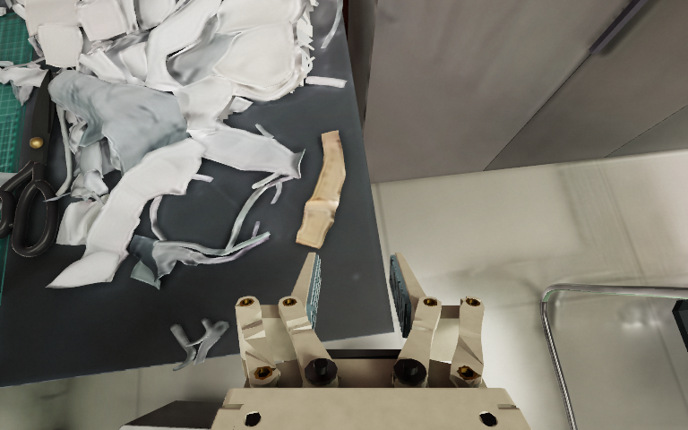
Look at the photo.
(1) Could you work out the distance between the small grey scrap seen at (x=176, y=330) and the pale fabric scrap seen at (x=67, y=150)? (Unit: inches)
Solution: 9.8 inches or so.
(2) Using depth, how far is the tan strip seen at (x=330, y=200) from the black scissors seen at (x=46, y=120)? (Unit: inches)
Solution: It comes to 13.8 inches.
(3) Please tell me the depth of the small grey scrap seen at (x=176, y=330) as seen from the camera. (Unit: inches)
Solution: Depth: 13.7 inches.
